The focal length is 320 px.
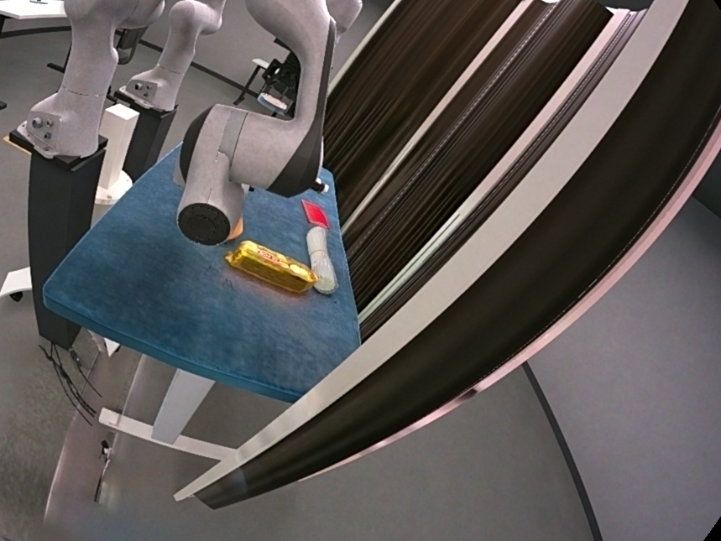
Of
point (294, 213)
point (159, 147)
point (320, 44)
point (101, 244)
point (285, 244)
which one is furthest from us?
point (159, 147)

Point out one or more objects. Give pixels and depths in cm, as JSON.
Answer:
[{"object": "golden snack package", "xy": [262, 259], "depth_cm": 59.0}]

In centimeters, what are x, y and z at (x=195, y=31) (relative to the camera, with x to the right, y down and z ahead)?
(-48.9, -73.8, 68.7)

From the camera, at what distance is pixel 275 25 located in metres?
0.306

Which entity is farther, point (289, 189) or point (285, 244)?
point (285, 244)

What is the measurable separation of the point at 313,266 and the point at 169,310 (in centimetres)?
36.9

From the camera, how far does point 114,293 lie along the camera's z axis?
0.370 metres

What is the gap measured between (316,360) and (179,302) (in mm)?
261

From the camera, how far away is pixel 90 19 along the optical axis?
265mm

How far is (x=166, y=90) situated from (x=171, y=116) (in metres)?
0.134

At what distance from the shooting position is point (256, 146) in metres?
0.337

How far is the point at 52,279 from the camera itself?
0.300 meters

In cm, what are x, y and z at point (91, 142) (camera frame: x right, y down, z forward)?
(-57.3, -27.7, 47.1)

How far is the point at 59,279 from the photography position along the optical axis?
30.9 centimetres

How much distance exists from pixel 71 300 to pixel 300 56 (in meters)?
0.459

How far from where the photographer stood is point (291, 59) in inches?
23.19

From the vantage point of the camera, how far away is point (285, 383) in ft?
1.562

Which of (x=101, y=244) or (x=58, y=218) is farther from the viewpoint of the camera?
(x=58, y=218)
